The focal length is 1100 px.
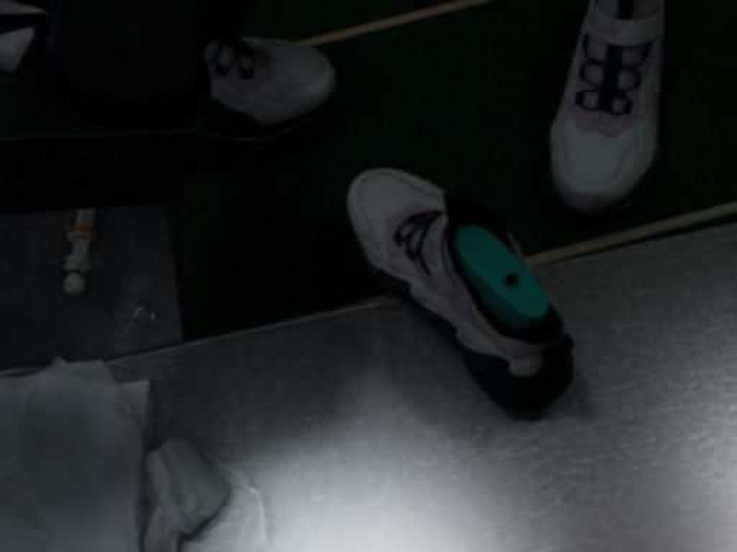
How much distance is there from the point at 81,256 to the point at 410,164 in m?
0.33

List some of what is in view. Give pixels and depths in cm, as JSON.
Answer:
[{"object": "white shoe", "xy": [583, 174], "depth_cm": 98.9}, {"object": "syringe", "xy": [77, 259], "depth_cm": 100.5}, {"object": "crumpled white rag", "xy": [193, 492], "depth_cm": 89.6}]

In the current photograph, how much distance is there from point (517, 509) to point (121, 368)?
0.37 m

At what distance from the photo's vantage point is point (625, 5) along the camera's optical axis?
93.7 cm

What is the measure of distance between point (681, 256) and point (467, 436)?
0.25 metres

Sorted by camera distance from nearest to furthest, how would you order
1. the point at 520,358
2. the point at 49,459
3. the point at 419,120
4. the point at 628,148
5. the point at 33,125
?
the point at 33,125
the point at 520,358
the point at 49,459
the point at 628,148
the point at 419,120

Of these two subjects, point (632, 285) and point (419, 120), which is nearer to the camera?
point (632, 285)

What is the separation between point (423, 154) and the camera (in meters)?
1.08

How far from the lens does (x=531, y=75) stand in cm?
111.3

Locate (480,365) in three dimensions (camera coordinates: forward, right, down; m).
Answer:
(0.900, 0.091, 0.073)

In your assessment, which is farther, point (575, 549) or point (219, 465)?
point (219, 465)

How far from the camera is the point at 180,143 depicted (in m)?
0.60

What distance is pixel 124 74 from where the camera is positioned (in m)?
0.58

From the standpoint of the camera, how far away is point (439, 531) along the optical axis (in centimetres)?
88.5

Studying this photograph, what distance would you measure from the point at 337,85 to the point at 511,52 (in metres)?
0.18

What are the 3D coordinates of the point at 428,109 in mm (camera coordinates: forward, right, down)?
(1107, 60, -167)

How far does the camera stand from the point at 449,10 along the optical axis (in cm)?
115.9

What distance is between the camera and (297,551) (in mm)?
889
